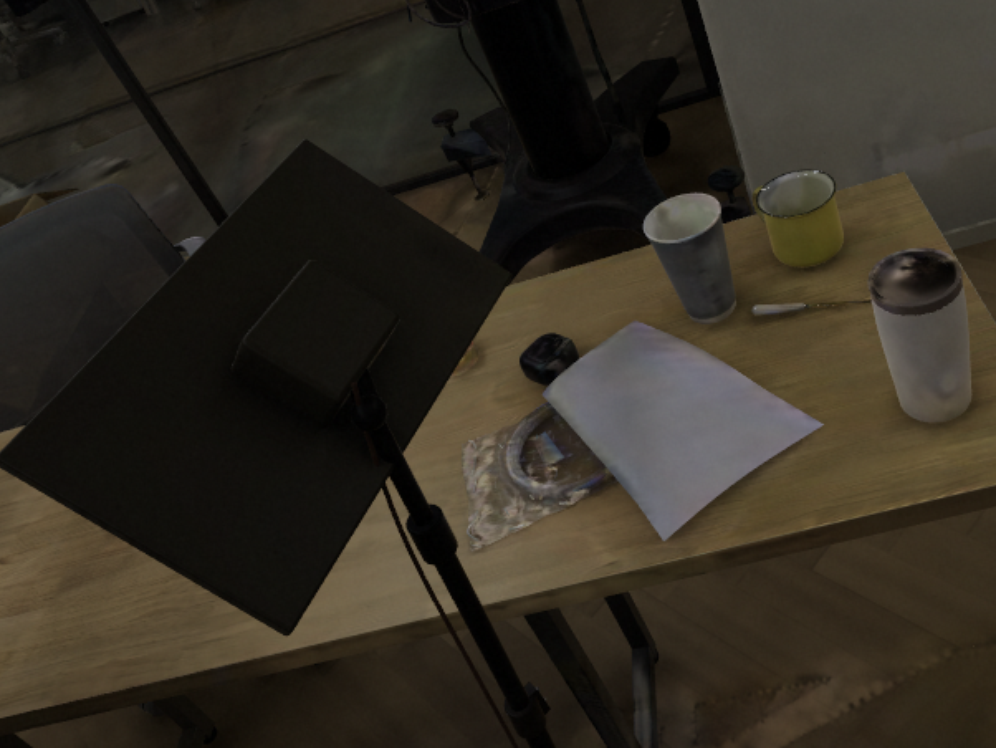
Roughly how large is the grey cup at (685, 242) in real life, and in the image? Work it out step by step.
Actual size: about 15.5 cm
Edges: (678, 195), (699, 324)
Apparent size = sqrt((699 - 678)^2 + (324 - 195)^2) = 131 px
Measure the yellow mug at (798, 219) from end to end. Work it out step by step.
Actual size: about 11.9 cm
Edges: (790, 172), (806, 266)
Apparent size = sqrt((806 - 790)^2 + (266 - 172)^2) = 95 px
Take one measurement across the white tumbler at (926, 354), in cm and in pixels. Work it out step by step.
Actual size: about 7.4 cm
Edges: (887, 361), (969, 347)
Apparent size = sqrt((969 - 887)^2 + (361 - 347)^2) = 83 px
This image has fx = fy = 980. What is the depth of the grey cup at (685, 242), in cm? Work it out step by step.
Distance from the camera = focal length * actual size / apparent size = 980 * 15.5 / 131 = 116.0 cm
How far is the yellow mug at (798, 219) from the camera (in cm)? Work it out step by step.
Distance from the camera = focal length * actual size / apparent size = 980 * 11.9 / 95 = 122.8 cm
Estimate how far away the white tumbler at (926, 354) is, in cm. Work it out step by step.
Distance from the camera = focal length * actual size / apparent size = 980 * 7.4 / 83 = 87.4 cm
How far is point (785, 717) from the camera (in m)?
1.468
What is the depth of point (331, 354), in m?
0.688
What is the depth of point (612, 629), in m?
1.682
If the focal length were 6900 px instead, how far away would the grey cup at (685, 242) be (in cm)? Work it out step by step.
Distance from the camera = focal length * actual size / apparent size = 6900 * 15.5 / 131 = 816.4 cm
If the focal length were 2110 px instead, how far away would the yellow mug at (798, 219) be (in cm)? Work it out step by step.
Distance from the camera = focal length * actual size / apparent size = 2110 * 11.9 / 95 = 264.3 cm
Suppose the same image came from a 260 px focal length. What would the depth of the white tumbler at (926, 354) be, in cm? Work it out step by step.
Distance from the camera = focal length * actual size / apparent size = 260 * 7.4 / 83 = 23.2 cm
